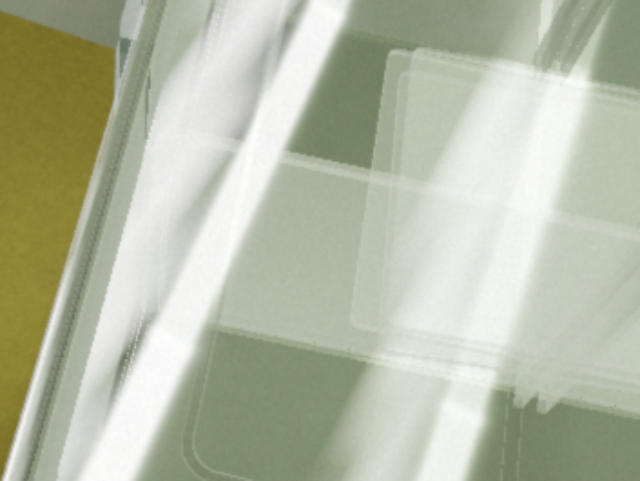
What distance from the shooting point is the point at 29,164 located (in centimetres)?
72.0

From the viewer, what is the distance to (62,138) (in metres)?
0.729

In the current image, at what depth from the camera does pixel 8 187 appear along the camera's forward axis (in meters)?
0.712

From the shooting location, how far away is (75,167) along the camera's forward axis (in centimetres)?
72.0

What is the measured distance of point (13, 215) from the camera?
0.703m

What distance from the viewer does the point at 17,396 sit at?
653 millimetres

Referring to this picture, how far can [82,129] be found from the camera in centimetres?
73.2

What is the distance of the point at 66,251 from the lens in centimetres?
69.4

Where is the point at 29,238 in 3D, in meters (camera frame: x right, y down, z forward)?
(-0.164, -0.001, 0.697)

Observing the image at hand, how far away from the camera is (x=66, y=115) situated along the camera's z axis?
737 mm
